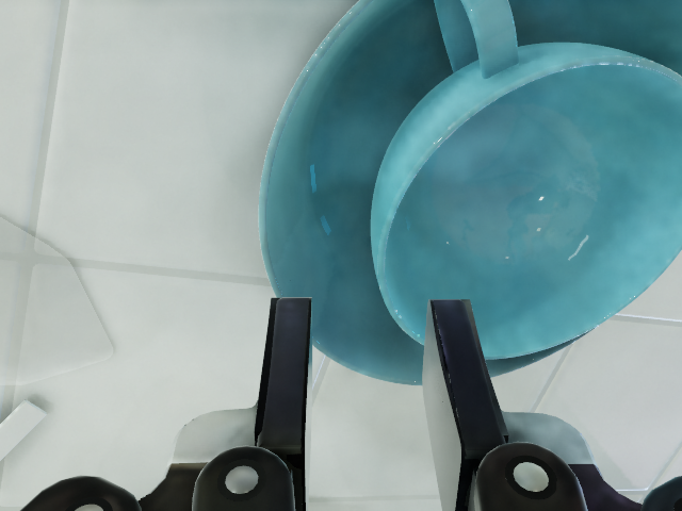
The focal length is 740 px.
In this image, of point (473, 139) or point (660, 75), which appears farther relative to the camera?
point (473, 139)

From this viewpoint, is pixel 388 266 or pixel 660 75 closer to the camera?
pixel 660 75

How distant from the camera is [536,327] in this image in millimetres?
245

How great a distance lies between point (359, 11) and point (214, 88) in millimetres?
63

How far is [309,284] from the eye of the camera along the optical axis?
22.3 cm

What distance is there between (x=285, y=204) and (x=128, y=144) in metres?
0.050

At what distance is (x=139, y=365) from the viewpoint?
25.8 centimetres

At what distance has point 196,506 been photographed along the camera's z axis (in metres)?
0.088

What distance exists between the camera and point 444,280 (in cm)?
24.8

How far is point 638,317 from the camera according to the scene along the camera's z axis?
33.1 centimetres

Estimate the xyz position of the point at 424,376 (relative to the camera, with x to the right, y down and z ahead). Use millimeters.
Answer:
(16, 22, 137)

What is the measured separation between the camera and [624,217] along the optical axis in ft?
0.795

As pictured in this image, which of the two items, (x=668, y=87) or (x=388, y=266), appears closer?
(x=668, y=87)

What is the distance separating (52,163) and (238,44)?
0.063m

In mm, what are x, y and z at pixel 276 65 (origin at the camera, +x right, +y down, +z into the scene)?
(-19, -56, 216)

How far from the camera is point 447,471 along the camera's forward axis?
0.112 m

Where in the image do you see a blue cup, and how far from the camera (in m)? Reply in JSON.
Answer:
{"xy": [605, 190], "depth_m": 0.245}

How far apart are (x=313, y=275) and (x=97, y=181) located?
0.070m
